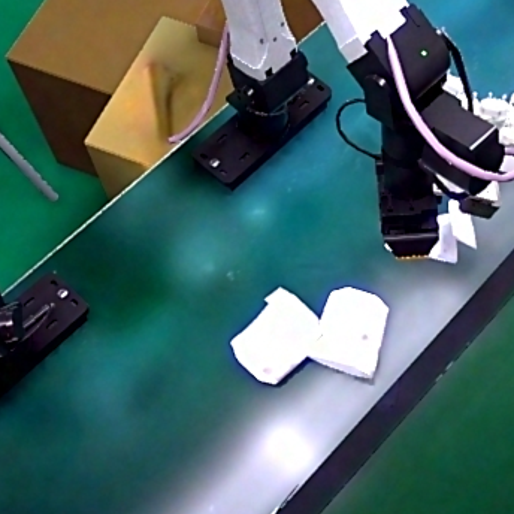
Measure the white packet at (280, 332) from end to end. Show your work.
Physical span ≈ 9.9 cm
Endpoints: (246, 366), (306, 307)
Span in pixels = √((306 − 246)² + (366 − 307)²) = 84 px
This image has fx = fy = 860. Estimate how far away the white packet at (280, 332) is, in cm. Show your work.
Distance from the camera = focal length × physical span ÷ span in pixels = 860 × 9.9 ÷ 84 = 101.4 cm
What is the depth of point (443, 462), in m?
0.961
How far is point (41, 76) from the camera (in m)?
1.659
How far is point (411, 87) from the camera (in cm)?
77.2
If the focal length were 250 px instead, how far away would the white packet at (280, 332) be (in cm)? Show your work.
Distance from the camera = focal length × physical span ÷ span in pixels = 250 × 9.9 ÷ 84 = 29.5 cm
